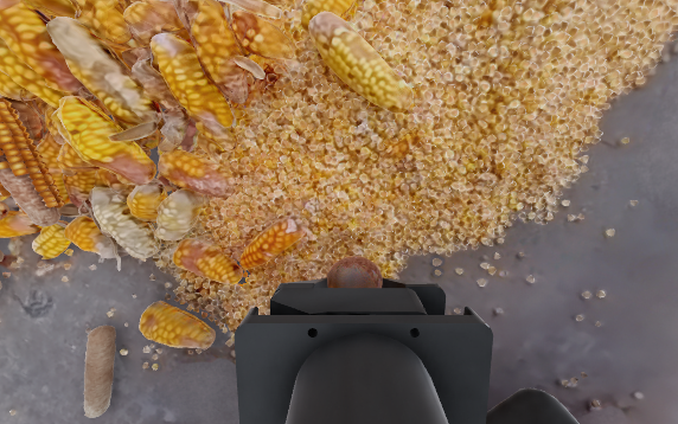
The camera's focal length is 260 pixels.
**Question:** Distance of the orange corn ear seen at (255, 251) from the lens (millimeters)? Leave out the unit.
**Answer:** 268

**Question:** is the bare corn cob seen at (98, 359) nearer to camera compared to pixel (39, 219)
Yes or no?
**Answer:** No.

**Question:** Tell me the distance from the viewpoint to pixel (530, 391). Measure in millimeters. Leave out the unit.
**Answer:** 243

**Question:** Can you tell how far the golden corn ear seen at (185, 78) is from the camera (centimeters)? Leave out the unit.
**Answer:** 20.8

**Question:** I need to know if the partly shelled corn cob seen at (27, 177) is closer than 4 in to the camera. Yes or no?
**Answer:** No.

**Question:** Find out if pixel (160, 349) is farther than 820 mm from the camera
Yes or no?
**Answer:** No.

